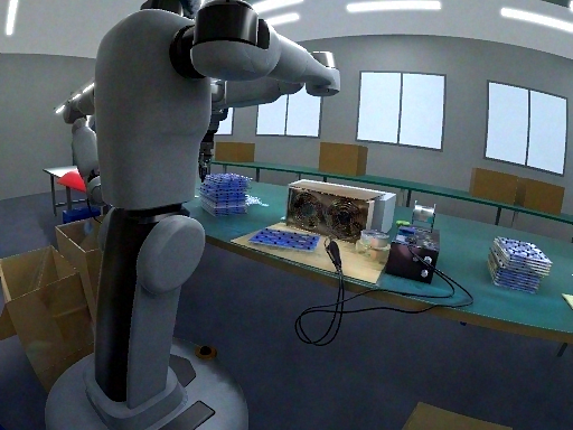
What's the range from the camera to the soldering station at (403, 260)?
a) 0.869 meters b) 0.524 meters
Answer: b
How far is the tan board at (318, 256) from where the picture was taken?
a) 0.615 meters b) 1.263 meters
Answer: a
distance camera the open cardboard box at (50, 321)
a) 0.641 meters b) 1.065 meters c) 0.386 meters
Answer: a
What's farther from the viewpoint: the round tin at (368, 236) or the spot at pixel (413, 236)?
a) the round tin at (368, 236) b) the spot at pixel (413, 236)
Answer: a
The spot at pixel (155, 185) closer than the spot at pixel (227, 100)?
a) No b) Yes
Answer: b
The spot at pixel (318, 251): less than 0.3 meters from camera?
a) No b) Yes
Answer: a
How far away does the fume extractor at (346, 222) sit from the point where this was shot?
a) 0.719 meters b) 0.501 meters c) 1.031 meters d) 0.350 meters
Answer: a
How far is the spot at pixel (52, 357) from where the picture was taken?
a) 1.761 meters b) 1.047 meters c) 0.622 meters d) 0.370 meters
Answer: c
